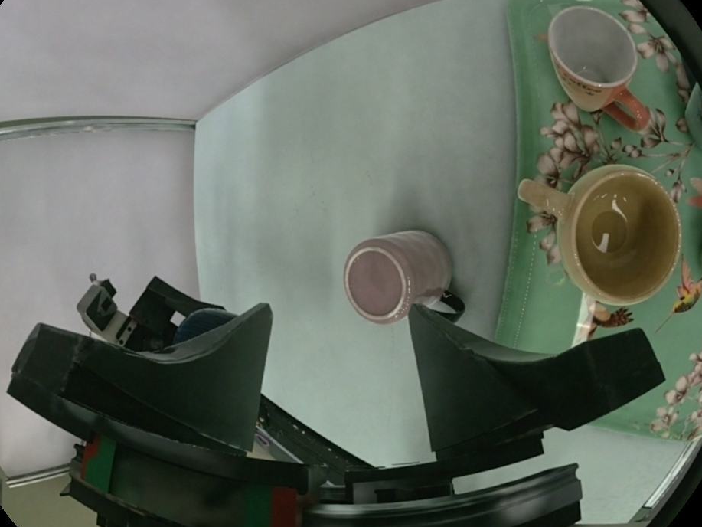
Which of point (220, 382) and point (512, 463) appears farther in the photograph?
point (220, 382)

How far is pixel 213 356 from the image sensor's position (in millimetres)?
80

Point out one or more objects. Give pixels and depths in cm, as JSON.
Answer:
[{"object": "orange mug", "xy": [586, 40], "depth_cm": 13.4}, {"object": "pink mug", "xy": [396, 258], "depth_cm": 25.3}, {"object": "beige container", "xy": [631, 217], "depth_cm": 16.7}]

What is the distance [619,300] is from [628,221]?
0.096 metres

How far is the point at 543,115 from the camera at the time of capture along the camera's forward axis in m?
0.212

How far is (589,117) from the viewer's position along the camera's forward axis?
183mm

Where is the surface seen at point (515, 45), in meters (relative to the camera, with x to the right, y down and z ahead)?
(0.165, -0.212, 0.199)

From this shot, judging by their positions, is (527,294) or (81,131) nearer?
(527,294)

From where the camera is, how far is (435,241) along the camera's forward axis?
1.007 feet

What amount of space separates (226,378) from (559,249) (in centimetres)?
22.5

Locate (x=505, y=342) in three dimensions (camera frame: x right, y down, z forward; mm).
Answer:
(159, 81, 265)

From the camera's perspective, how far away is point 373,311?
0.279m

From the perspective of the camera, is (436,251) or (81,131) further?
(81,131)

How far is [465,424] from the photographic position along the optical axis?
0.077 meters

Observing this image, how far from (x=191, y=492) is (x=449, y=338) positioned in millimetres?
89

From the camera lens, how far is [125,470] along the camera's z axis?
2.2cm

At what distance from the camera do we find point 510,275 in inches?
9.84

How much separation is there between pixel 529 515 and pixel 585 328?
0.280 meters
